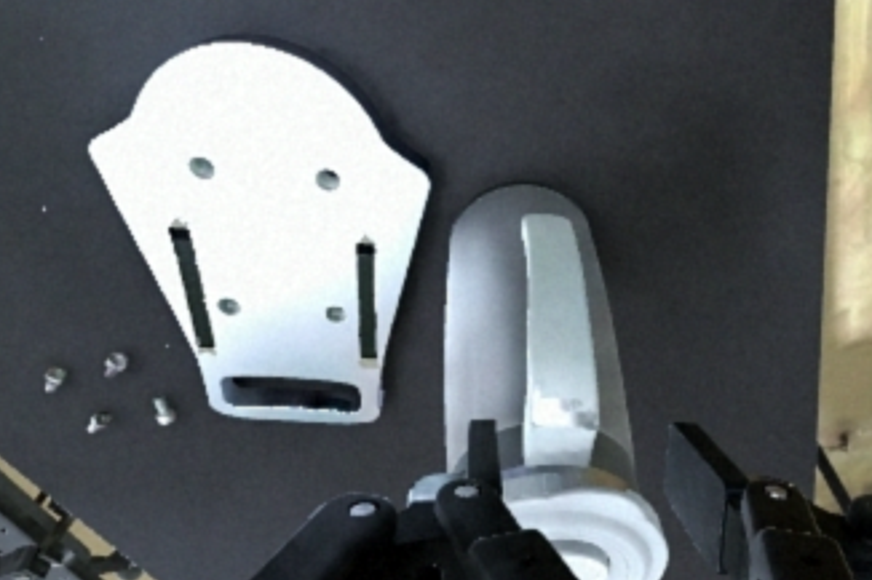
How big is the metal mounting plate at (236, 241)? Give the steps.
Real size ~ 26.9 cm
Edges: (203, 40), (379, 408)
Size in the image = sqrt((379 - 203)**2 + (408 - 40)**2) = 408 px
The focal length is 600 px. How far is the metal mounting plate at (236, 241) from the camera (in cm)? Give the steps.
Depth = focal length * real size / size in the image = 600 * 26.9 / 408 = 39.6 cm
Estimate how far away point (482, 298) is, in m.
0.29
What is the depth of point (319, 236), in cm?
37.6
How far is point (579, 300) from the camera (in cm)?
22.7
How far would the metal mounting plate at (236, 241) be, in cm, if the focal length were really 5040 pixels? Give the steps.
Depth = focal length * real size / size in the image = 5040 * 26.9 / 408 = 332.3 cm
